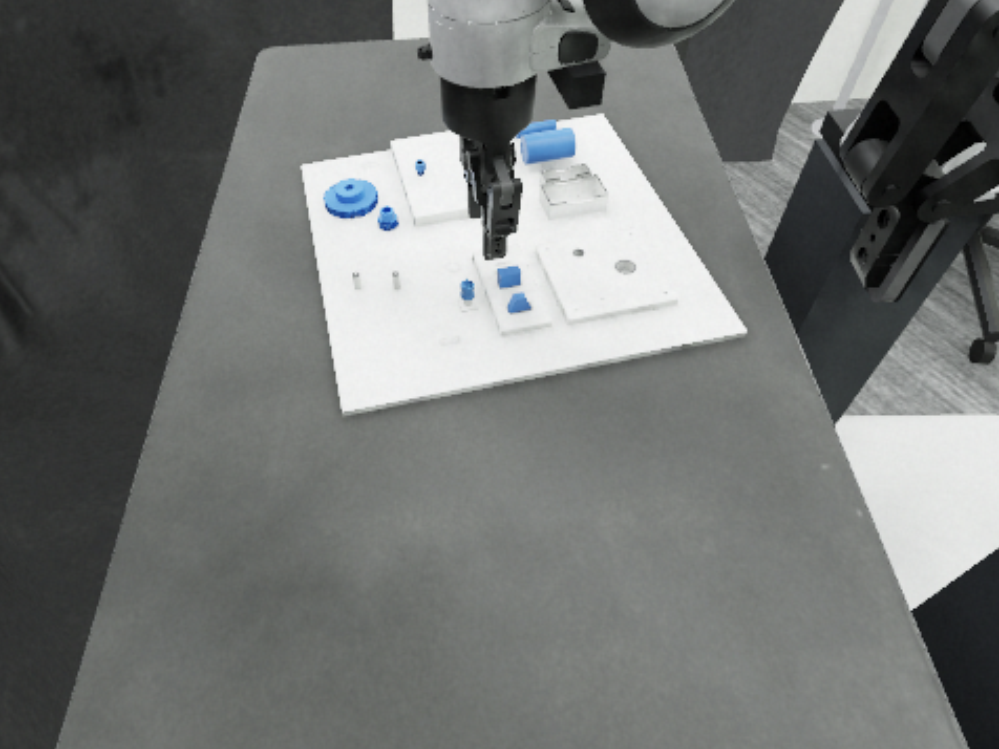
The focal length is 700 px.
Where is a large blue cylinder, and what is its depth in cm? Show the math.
Position in the image: (553, 147)
Edge pixels: (520, 150), (574, 141)
Apparent size = √((574 - 520)² + (150 - 141)²) = 55 px
Physical size ≈ 6.3 cm
Depth = focal length · physical size / apparent size = 700 · 6.3 / 55 = 80.2 cm
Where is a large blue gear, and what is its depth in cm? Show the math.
Position in the image: (345, 200)
Edge pixels: (323, 199), (377, 199)
Apparent size = 377 - 323 = 54 px
Physical size ≈ 6.2 cm
Depth = focal length · physical size / apparent size = 700 · 6.2 / 54 = 80.4 cm
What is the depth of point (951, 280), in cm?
170.2
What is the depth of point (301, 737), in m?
0.470
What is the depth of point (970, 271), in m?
1.579
